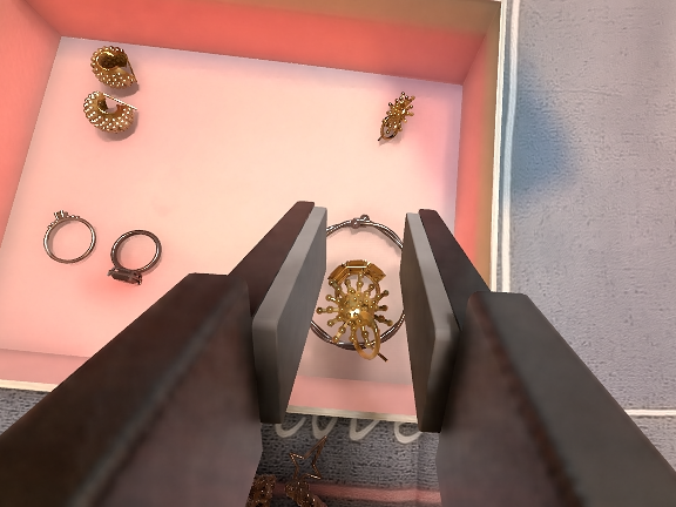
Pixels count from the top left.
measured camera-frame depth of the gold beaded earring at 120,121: 15.7cm
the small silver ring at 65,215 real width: 2.1cm
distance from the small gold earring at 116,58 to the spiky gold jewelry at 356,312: 17.3cm
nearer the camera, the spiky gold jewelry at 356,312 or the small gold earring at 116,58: The spiky gold jewelry
